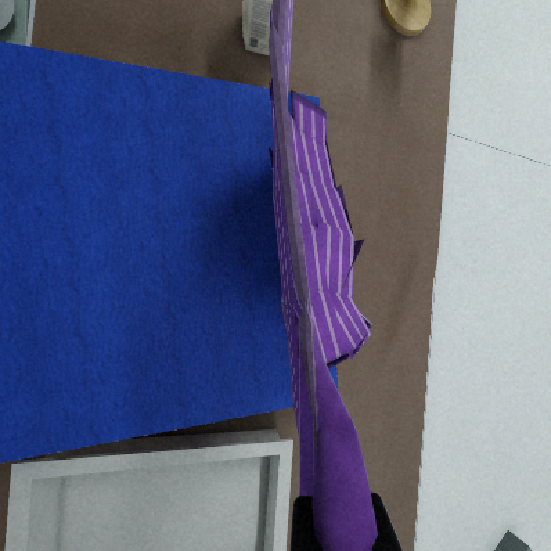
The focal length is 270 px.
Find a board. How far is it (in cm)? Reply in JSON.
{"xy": [110, 319], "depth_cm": 35.1}
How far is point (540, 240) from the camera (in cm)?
74.9
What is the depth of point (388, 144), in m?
0.60
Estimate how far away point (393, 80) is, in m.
0.60
